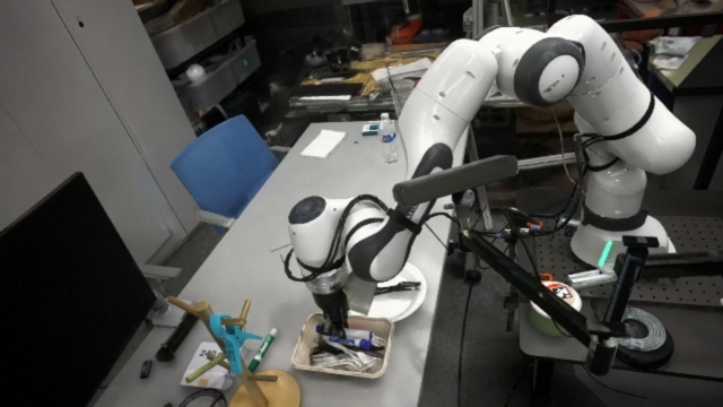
In terms of depth, which comes first from the camera: the tray at (376,327) or the clear water bottle at (391,138)? Answer: The tray is nearer.
Checking: how far is the round reel at (660,354) from the clear water bottle at (391,138) in cm? Roughly is fine. Answer: That's roughly 103 cm.
Compared with the spot at (15,395), is the round reel at (660,354) farther from the camera? Yes or no? Answer: Yes
Say whether the spot at (247,152) is located less than 280 cm from the camera that shot this. Yes or no? Answer: Yes
Looking at this photo, would you say the spot at (358,201) is nearer to the camera than the spot at (379,292)? Yes or no? Answer: Yes
